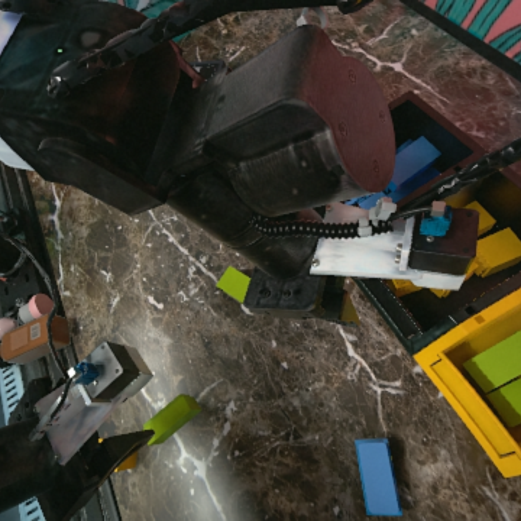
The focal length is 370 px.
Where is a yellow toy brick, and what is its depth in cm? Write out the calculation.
Position in the image: (494, 249)
Edges: (490, 236), (504, 269)
Size in the image = sqrt((504 - 490)**2 + (269 - 236)**2) = 36 px
Real size ~ 3.9 cm
Depth = focal length * real size / size in the image = 370 * 3.9 / 36 = 40.1 cm
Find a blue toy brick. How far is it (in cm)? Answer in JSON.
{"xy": [378, 459], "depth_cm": 35.6}
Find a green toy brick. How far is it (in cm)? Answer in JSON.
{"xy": [511, 395], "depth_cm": 34.7}
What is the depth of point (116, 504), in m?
0.440
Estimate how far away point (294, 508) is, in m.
0.383
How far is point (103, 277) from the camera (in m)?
0.569
